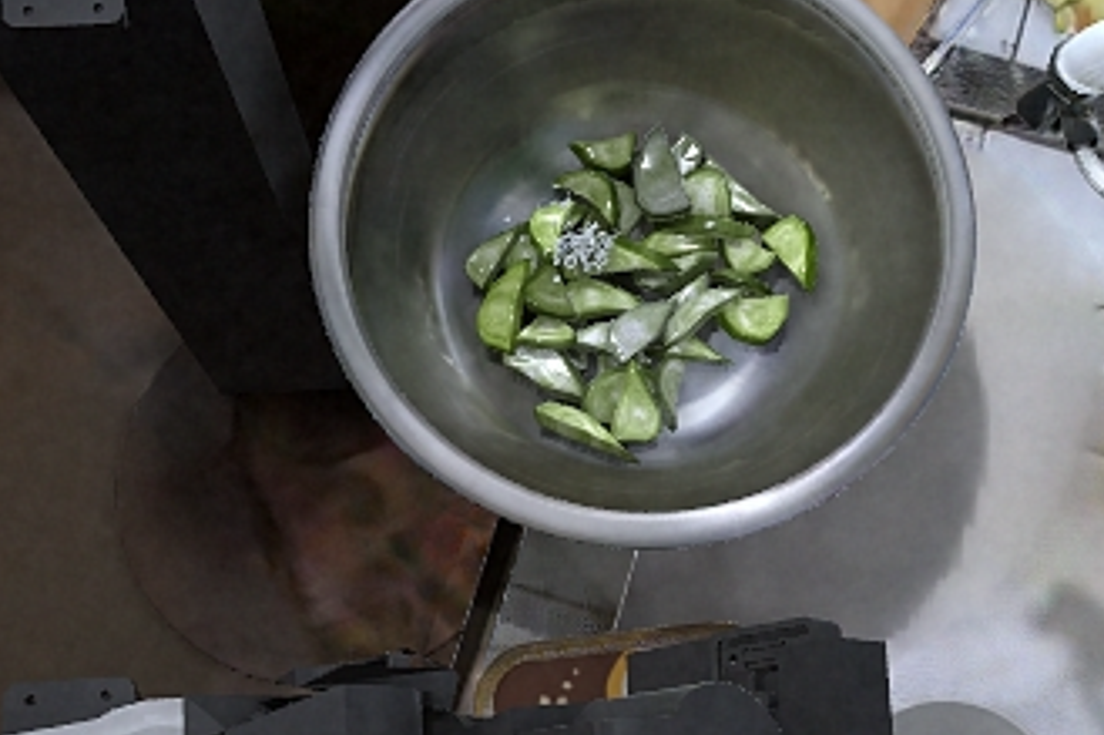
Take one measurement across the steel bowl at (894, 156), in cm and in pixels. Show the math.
True size ~ 34.5 cm
Edges: (309, 234), (975, 234)
Size in the image = 975 - 309 = 666 px
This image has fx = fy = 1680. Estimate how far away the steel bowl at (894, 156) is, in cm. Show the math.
Distance = focal length * true size / size in the image = 1680 * 34.5 / 666 = 87.0 cm
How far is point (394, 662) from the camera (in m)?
0.50
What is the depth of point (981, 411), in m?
1.04
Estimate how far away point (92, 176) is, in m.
1.24
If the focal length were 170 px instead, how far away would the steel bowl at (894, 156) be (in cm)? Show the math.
Distance = focal length * true size / size in the image = 170 * 34.5 / 666 = 8.8 cm
